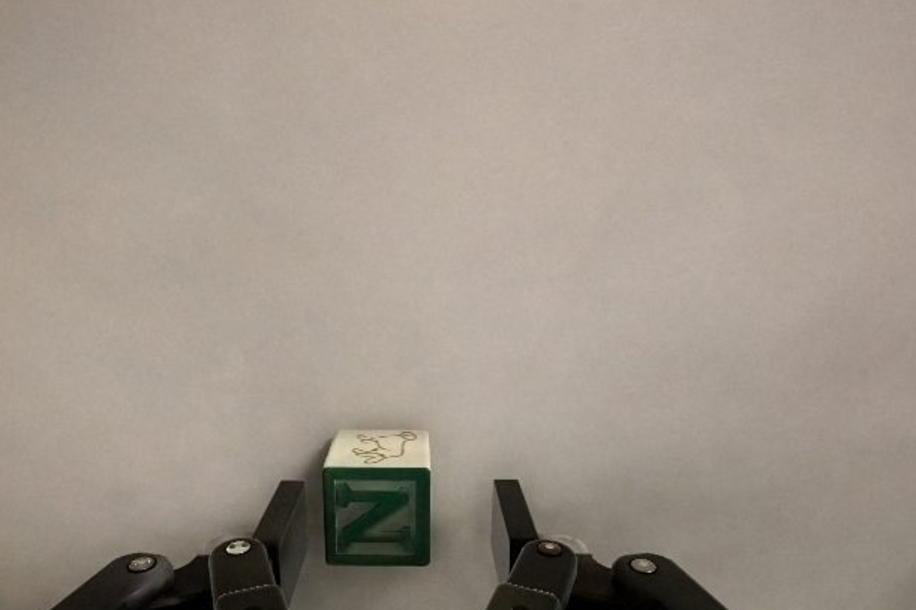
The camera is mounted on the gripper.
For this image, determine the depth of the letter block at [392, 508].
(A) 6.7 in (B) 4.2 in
A
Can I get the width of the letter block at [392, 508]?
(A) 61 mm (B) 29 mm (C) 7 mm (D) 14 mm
B
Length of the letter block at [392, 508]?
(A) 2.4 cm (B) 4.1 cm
B
